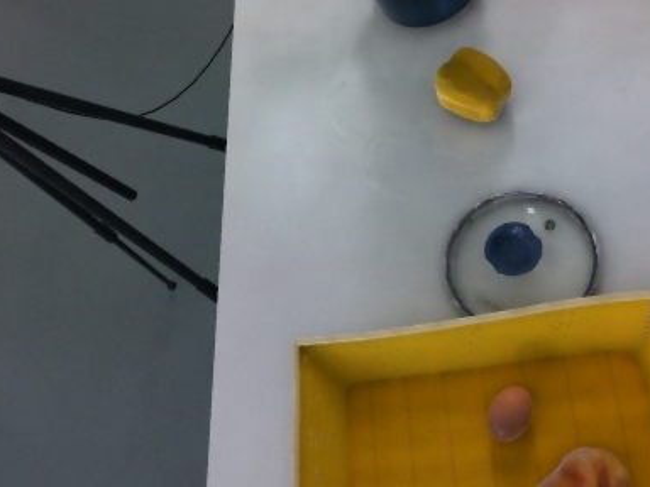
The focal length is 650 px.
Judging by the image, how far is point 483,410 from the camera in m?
0.701

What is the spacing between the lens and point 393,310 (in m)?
0.788

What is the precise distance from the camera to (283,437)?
794 millimetres

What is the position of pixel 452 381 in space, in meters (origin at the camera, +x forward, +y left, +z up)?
(0.723, -0.143, -0.154)

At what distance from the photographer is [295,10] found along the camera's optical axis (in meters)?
0.996

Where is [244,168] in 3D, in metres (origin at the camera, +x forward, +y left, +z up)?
(0.942, 0.116, 0.109)

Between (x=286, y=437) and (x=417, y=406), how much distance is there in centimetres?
17.1

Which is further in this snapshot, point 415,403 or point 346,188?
point 346,188

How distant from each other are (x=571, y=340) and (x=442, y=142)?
0.982 feet

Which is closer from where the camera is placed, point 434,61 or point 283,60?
point 434,61

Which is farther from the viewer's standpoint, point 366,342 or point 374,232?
point 374,232

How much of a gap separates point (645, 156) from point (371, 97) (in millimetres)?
358

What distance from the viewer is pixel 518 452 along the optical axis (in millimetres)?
674

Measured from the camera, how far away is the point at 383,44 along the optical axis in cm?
91.3

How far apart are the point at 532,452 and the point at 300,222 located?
0.407 m

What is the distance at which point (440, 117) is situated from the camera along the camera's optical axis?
33.18 inches

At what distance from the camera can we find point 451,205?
80.0 cm

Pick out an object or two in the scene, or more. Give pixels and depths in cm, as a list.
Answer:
- yellow bell pepper (471, 92): 77.0 cm
- brown egg (505, 411): 65.1 cm
